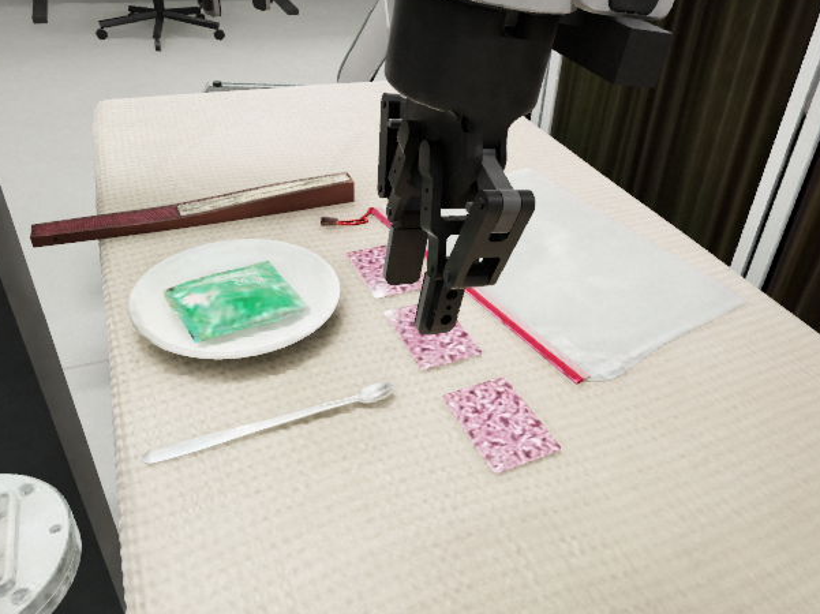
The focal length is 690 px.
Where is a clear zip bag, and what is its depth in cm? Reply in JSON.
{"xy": [599, 287], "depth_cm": 68.7}
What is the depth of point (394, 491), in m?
0.47
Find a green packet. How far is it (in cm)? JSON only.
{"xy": [221, 311], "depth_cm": 58.2}
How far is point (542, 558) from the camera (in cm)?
43.4
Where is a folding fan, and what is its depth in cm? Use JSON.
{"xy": [307, 197], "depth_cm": 77.2}
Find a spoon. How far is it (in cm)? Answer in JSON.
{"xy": [169, 452], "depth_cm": 47.8}
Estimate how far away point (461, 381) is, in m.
0.56
